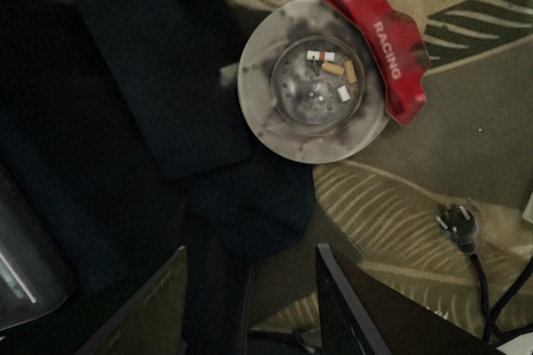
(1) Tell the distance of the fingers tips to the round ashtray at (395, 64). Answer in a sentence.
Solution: I estimate 0.236 metres.
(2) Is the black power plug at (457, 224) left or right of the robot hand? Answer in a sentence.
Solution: That's right.
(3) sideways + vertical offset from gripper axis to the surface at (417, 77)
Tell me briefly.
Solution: Roughly 0.129 metres right and 0.096 metres up.
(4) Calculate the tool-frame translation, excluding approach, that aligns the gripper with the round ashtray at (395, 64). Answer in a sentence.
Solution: It's 0.108 metres right and 0.105 metres up.
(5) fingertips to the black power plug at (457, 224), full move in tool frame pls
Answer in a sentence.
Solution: Move the gripper 0.199 metres right, 0.043 metres down and 0.240 metres forward.
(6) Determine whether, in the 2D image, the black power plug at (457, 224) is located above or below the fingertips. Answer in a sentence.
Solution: The black power plug at (457, 224) appears above the fingertips in the 2D image.
